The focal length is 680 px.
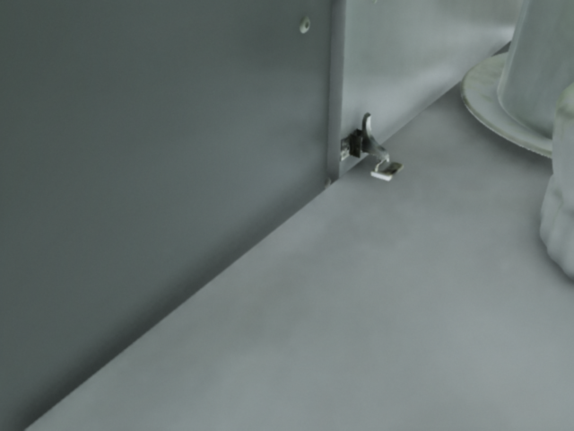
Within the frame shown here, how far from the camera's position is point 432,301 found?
0.349 metres

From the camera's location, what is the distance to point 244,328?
33.2 centimetres

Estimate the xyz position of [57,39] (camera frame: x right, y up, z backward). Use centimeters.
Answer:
(-8.4, 6.4, -24.8)

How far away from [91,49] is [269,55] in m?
0.126

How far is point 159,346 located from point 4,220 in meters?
0.103

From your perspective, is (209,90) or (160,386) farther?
(209,90)

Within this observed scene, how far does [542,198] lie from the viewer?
433 millimetres

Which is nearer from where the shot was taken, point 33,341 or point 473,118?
point 33,341

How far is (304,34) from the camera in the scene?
0.391 meters

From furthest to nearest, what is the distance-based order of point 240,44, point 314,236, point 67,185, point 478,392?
point 314,236, point 240,44, point 478,392, point 67,185

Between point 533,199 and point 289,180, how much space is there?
0.156m

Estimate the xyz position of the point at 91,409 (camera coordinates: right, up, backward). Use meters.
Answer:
(-0.084, -0.083, -0.290)

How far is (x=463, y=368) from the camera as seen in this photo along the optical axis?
30.9 cm

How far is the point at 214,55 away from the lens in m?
0.328

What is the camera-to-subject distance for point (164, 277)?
347mm

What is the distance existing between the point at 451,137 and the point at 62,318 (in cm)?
32.3

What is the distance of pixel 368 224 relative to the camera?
0.409m

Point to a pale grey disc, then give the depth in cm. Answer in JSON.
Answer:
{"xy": [473, 85], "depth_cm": 55.5}
